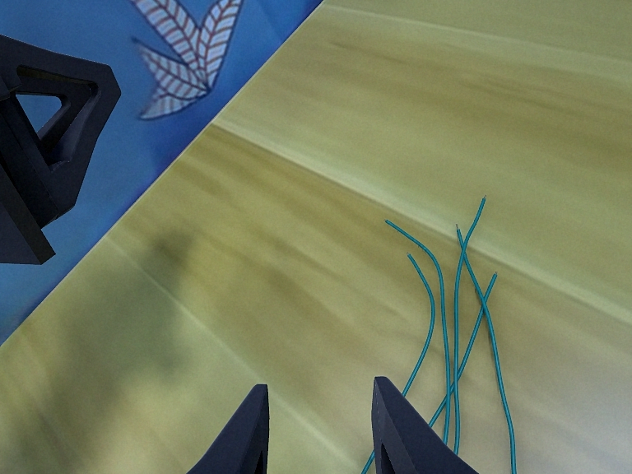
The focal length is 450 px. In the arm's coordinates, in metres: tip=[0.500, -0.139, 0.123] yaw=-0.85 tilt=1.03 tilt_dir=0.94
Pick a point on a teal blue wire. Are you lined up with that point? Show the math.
Teal blue wire: pixel (425, 284)
Going straight down, the gripper lands at: (412, 454)
Offset right in the image ≈ 0.020 m
Offset up in the image ≈ 0.092 m
Image right, in the arm's axes = (cos(yaw), sin(yaw)) = (cos(-0.85), sin(-0.85)) = (0.660, -0.751)
Image up, in the arm's axes = (-sin(yaw), cos(yaw)) = (0.751, 0.660)
Move = offset right × image right + offset up × image up = 0.020 × (0.660, -0.751) + 0.092 × (0.751, 0.660) = (0.082, 0.046) m
New position = tip + move = (0.500, -0.139) + (0.082, 0.046) = (0.582, -0.093) m
Length of the move = √(0.082² + 0.046²) = 0.094 m
Lined up (within 0.02 m)? 0.094 ≥ 0.02, so no
